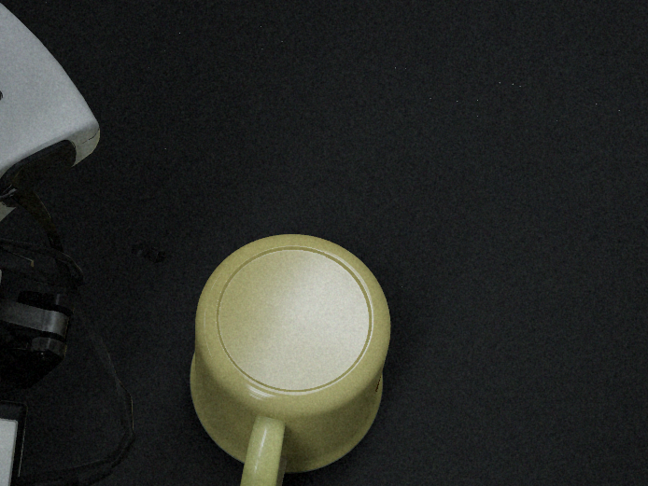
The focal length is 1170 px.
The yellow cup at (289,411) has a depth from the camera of 494 millimeters.
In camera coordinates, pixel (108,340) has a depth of 591 millimeters.
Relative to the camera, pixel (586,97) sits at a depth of 669 millimeters.
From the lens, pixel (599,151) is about 655 millimeters away.
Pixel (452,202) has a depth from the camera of 635 millimeters.
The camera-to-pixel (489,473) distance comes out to 574 millimeters.
